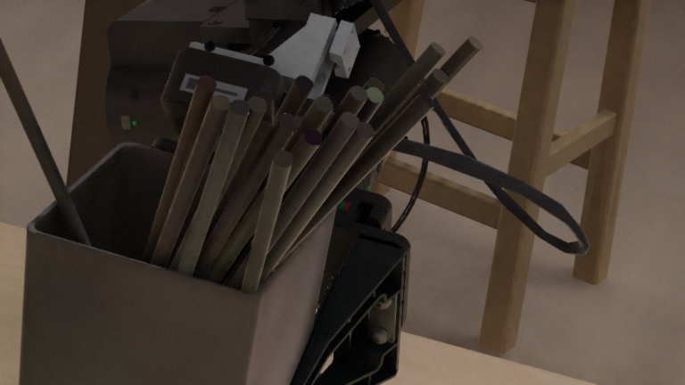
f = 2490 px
Depth-wise, of the surface at 88,102 and the surface at 45,293, the nearer is the surface at 45,293.
From the viewpoint of this photo, the chopstick at 43,148 is 35 inches away.
The depth of the surface at 146,380 is 34 inches.
The camera sees the surface at 487,176 at a depth of 37 inches.
The depth of the surface at 75,167 is 91 inches.
The surface at 88,102 lies at a distance from the surface at 146,380 of about 56 inches.
